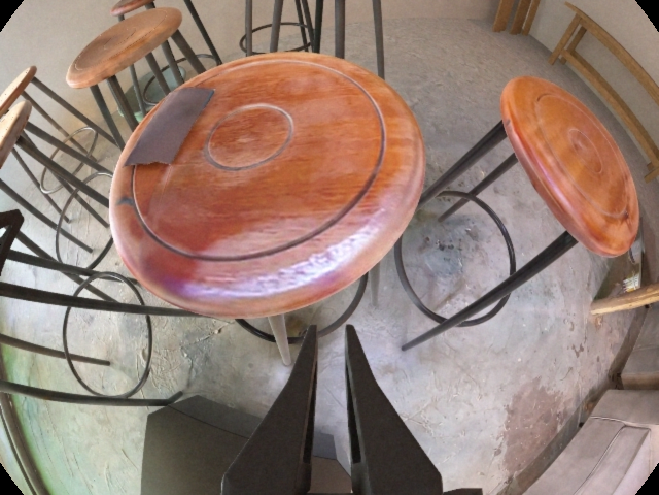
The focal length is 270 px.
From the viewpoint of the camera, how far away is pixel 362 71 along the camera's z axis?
263mm

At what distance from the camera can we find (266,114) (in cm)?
24.5

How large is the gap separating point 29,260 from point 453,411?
1386mm

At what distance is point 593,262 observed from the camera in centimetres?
103.7

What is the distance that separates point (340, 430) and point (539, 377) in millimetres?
885

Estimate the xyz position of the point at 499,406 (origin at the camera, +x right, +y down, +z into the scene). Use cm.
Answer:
(68.5, 64.0, 80.7)

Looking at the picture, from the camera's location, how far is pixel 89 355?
0.799 metres

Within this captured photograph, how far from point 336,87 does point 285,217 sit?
162mm

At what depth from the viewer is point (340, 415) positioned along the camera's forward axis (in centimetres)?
80.6

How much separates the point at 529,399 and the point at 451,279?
2.206ft

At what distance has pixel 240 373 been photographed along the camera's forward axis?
841 mm

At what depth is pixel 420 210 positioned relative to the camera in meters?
1.080

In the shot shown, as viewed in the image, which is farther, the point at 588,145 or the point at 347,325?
the point at 588,145

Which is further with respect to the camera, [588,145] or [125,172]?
[588,145]

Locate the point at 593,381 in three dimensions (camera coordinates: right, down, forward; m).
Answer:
(1.393, 0.703, 0.811)

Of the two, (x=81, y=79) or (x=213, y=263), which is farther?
(x=81, y=79)

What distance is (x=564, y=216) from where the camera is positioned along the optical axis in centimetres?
22.9
